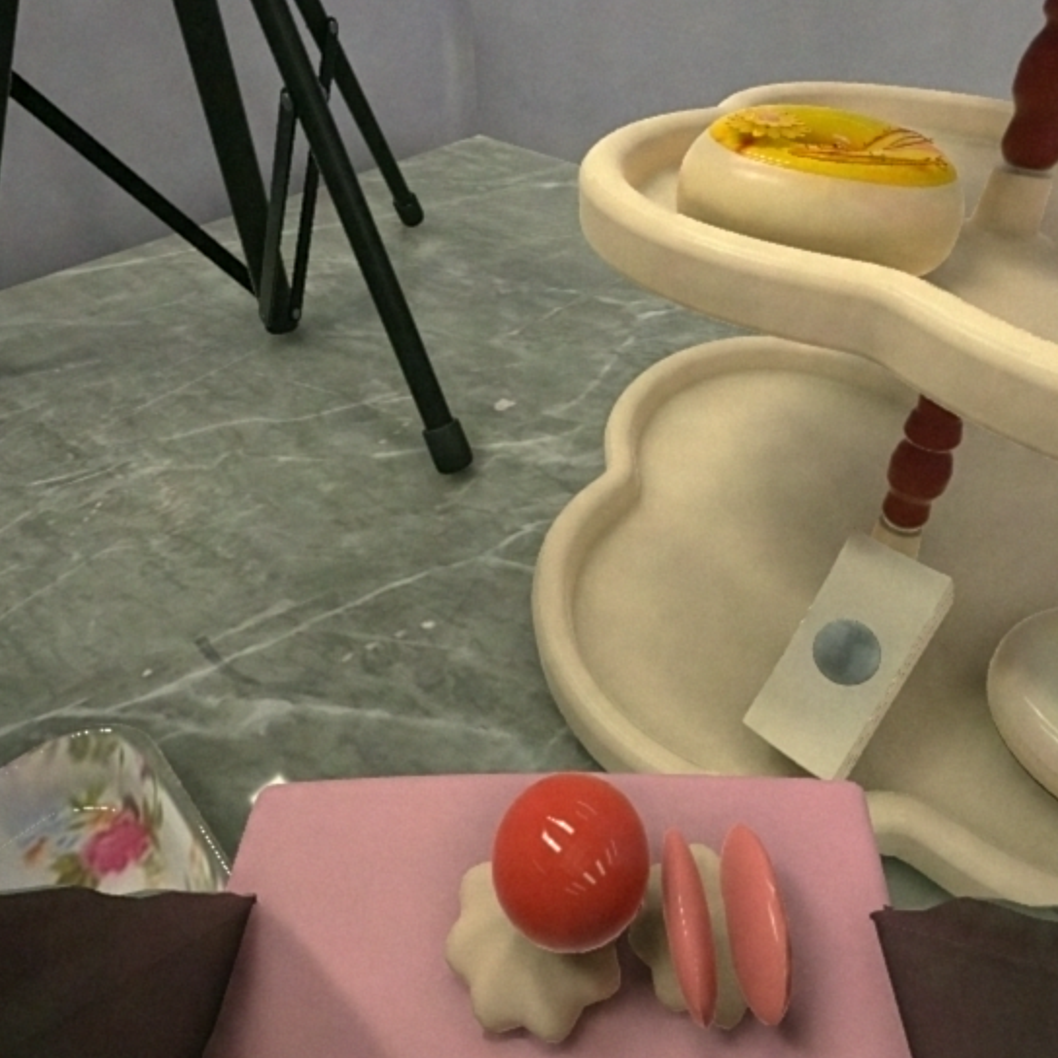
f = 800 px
Looking through the camera, the white cake slice located at x=883, y=631 is about 9 inches away.
